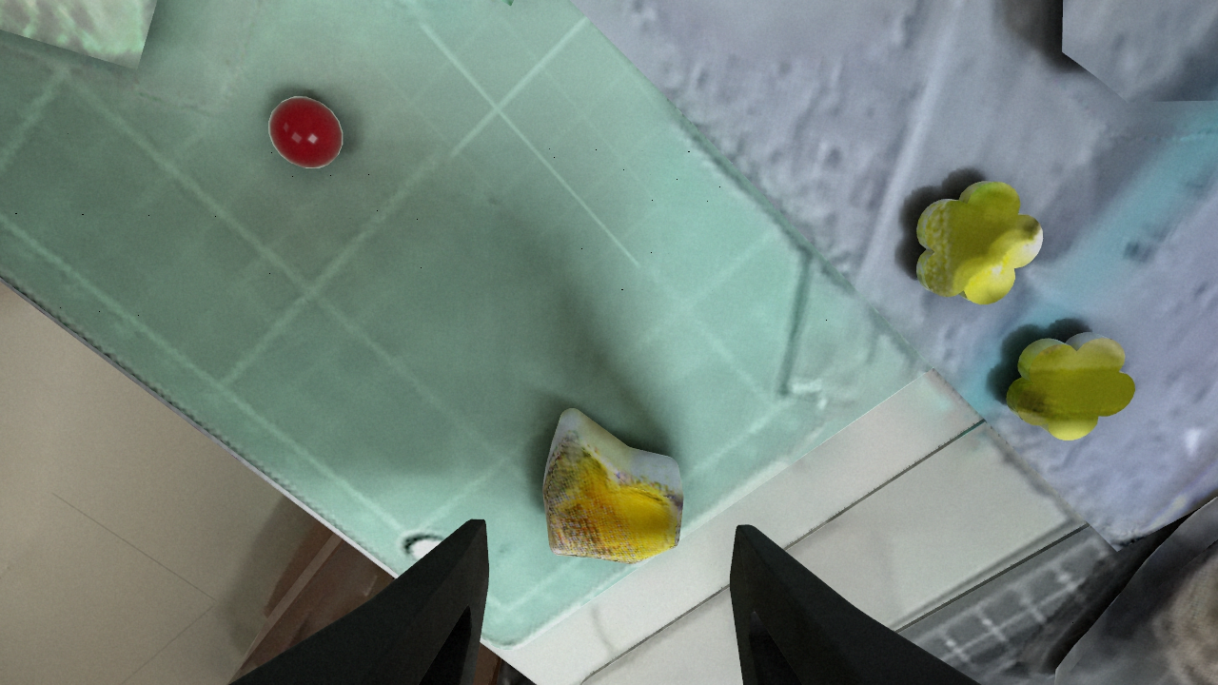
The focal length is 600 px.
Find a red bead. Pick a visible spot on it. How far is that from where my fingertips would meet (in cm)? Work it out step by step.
Where the fingertips would meet: pixel (610, 549), depth ≈ 11.0 cm
Red bead: pixel (300, 145), depth ≈ 9.2 cm
Ahead = object depth − fingertip depth = 9.2 − 11.0 = -1.8 cm
Right of the fingertips ≈ -4.8 cm
Down from the fingertips ≈ -6.8 cm
Straight-line distance = √(ahead² + right² + down²) = √((-1.8)² + (-4.8)² + (-6.8)²) = 8.5 cm
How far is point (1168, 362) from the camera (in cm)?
11.6
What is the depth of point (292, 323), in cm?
11.4
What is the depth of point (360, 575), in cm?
93.5
